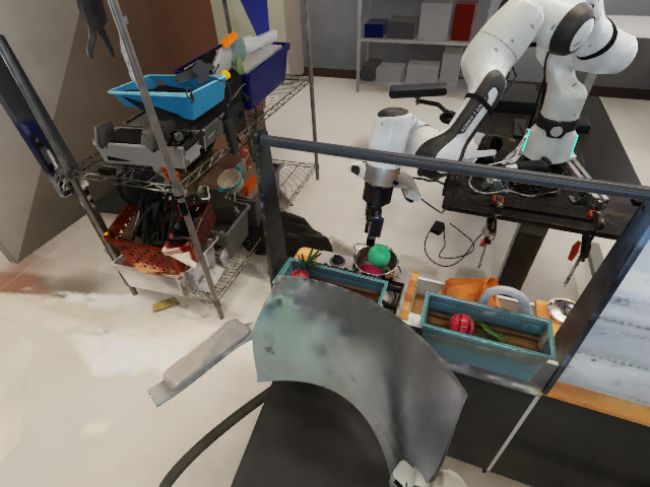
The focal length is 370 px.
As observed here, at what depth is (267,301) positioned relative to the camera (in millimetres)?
861

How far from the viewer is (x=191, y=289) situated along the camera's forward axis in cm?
173.3

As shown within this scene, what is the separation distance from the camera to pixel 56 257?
83.99 inches

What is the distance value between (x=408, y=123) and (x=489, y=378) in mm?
632

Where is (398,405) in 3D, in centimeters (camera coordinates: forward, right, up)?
(75.4, 14.9, -32.7)

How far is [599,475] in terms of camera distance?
0.985 meters

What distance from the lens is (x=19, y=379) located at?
60.74 inches

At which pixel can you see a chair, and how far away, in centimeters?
(334,383), 89.1 centimeters

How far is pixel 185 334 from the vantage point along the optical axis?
169.4 cm

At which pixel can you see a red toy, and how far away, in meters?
[466,321], 0.798 meters

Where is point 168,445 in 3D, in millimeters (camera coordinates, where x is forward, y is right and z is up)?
(1326, -557, -720)

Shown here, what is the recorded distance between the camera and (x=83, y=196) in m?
1.515

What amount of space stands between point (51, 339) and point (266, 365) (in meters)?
1.357

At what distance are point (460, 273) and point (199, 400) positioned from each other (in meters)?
1.365

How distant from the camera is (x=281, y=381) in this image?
977 mm

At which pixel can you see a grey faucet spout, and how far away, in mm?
(488,292), 816 mm

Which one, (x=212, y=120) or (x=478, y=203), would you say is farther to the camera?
(x=212, y=120)

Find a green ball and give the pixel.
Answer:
(382, 260)

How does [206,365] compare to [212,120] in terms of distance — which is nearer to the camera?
[206,365]

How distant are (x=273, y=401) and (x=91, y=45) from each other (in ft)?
3.385

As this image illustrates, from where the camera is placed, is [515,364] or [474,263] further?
[474,263]
